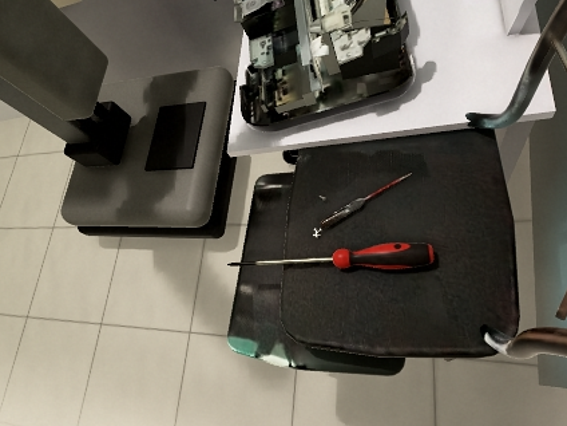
quick check: the point at (202,229) or the black chair at (367,322) closer to cam?
Answer: The black chair at (367,322).
Looking at this photo, what's the depth of the point at (373,323)? Round it.
Answer: 19 in.
Report the depth value at the point at (480,138). Round it.
Answer: 21 in.
The point at (162,125) or the point at (309,35): which one is nearer the camera?
Answer: The point at (309,35).
what depth is the point at (397,366) at
Round it.
Answer: 20 in.
From the camera, how far is the point at (371,89)? Round it.
Answer: 23 in.
